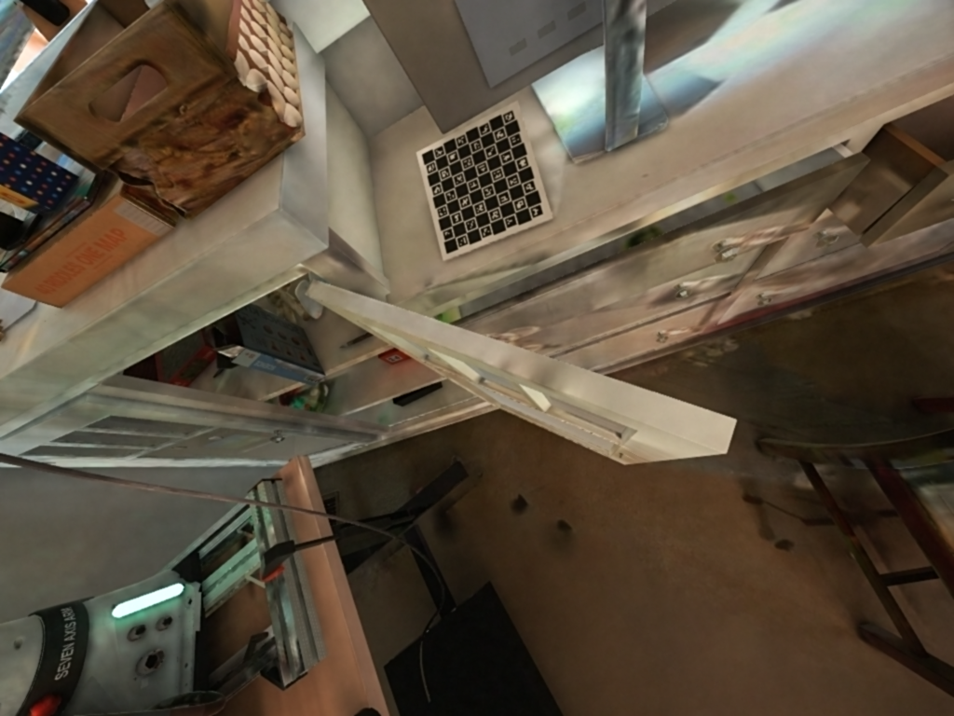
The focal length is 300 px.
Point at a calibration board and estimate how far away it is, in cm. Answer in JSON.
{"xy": [485, 168], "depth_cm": 46.2}
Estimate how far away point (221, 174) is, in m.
0.339
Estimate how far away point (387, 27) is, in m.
0.367
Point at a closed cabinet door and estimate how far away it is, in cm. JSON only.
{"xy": [187, 433], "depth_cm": 81.1}
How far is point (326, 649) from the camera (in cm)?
42.2
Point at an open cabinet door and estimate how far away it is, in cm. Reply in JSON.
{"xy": [616, 416], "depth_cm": 24.7}
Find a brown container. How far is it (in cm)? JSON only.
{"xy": [145, 116], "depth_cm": 28.5}
